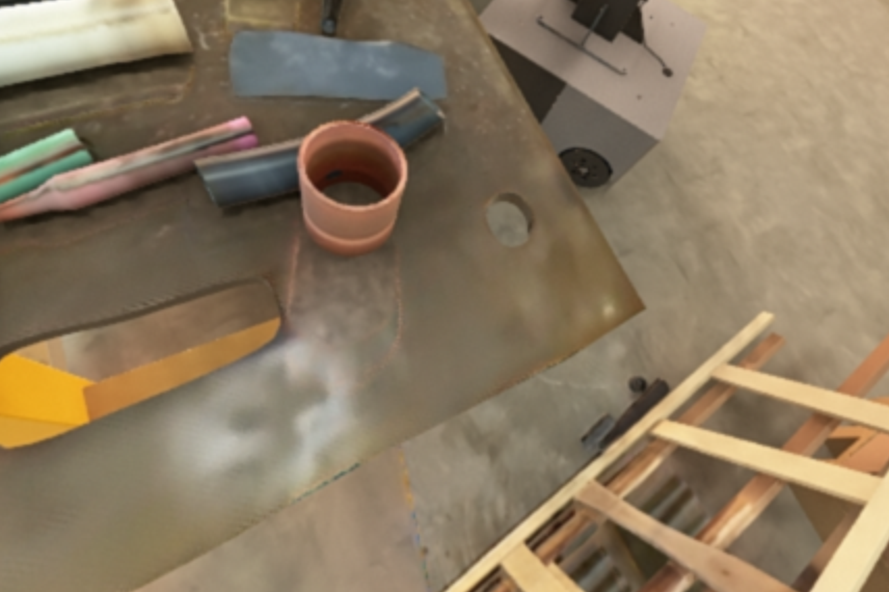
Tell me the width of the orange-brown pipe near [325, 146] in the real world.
4.5 cm
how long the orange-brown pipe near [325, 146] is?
7.2 cm
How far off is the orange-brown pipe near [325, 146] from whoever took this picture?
23.0 cm
